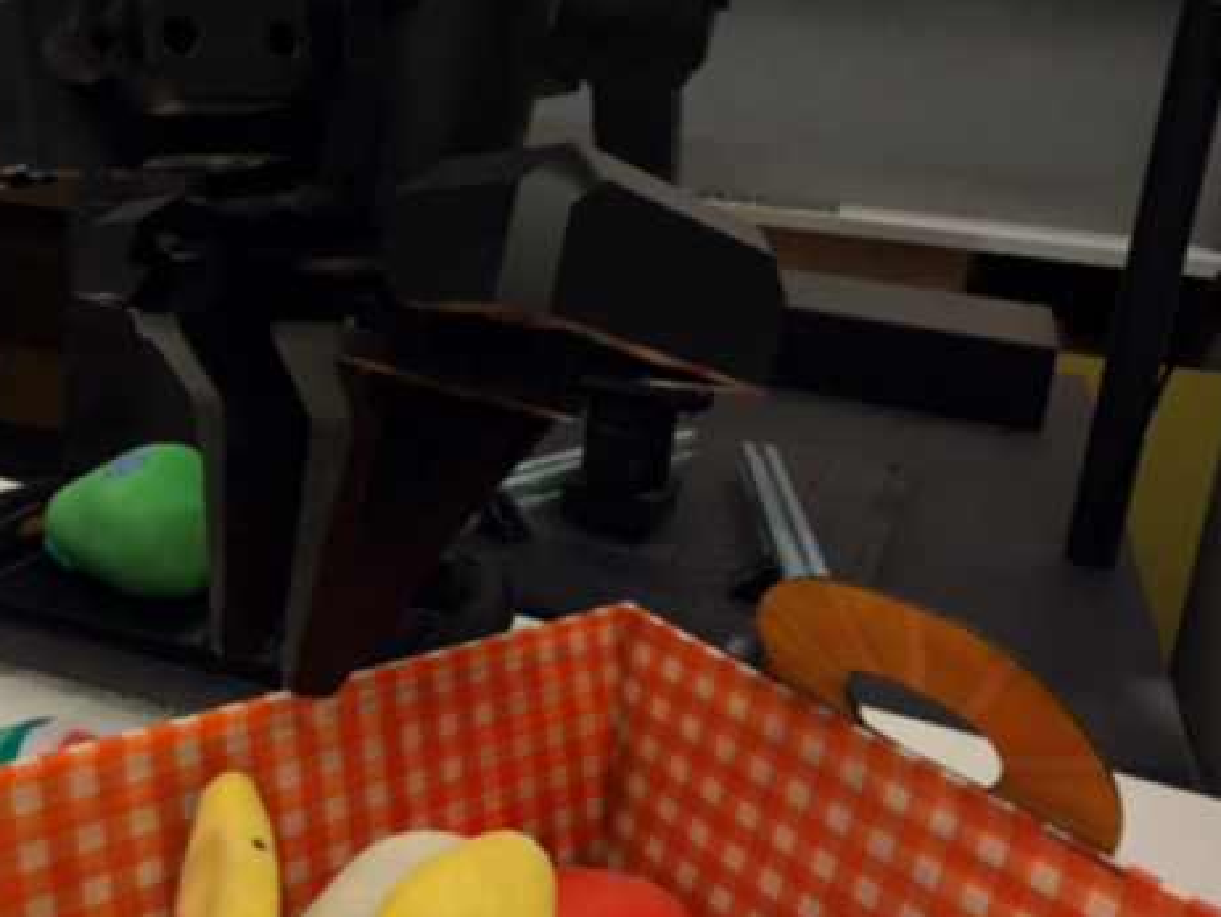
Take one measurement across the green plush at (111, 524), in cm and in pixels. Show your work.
Actual span ≈ 5.3 cm
Opposite edges: (108, 462), (115, 586)
Span in pixels = √((115 - 108)² + (586 - 462)²) = 124 px
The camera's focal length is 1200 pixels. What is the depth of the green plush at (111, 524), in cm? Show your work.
Depth = focal length · actual span / span in pixels = 1200 · 5.3 / 124 = 51.3 cm
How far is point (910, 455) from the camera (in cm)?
107.3
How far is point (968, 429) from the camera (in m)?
1.196
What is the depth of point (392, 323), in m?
0.218
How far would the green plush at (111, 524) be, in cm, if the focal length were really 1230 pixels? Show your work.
Depth = focal length · actual span / span in pixels = 1230 · 5.3 / 124 = 52.6 cm
